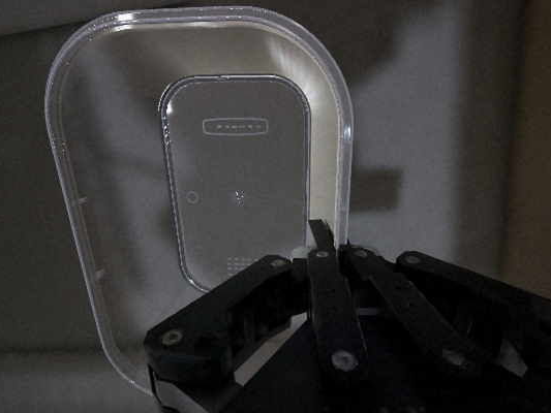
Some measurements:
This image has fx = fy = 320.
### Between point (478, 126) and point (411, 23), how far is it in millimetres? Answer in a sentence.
The actual distance between point (411, 23) and point (478, 126) is close to 73 millimeters.

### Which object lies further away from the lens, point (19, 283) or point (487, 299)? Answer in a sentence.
From the camera's viewpoint, the farther of point (19, 283) and point (487, 299) is point (19, 283).

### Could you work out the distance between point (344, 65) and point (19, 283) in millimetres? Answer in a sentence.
Measured in 3D, the distance from point (344, 65) to point (19, 283) is 305 millimeters.

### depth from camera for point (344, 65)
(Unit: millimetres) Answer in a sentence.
Along the camera's viewing axis, point (344, 65) is 192 millimeters out.

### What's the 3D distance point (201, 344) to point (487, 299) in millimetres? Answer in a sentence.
As the crow flies, point (201, 344) to point (487, 299) is 89 millimeters.

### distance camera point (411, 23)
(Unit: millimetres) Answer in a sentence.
The range from the camera to point (411, 23) is 182 millimeters.

